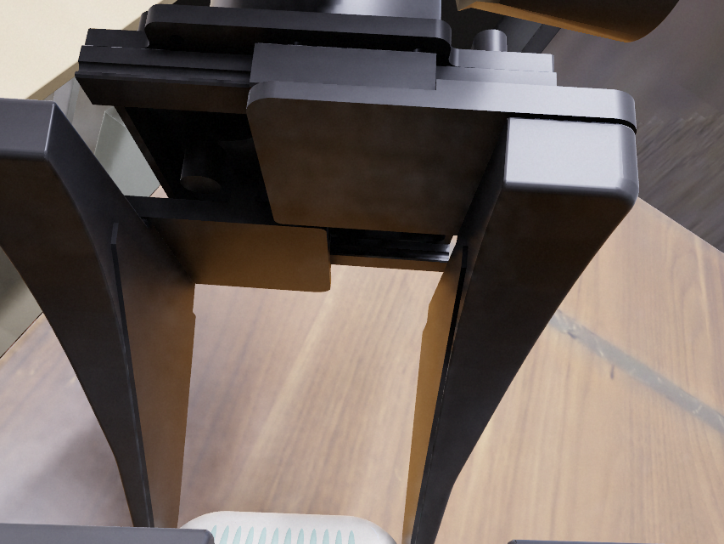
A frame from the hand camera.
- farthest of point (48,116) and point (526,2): Point (526,2)
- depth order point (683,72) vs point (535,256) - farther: Point (683,72)
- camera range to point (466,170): 11.9 centimetres
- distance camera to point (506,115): 10.2 centimetres
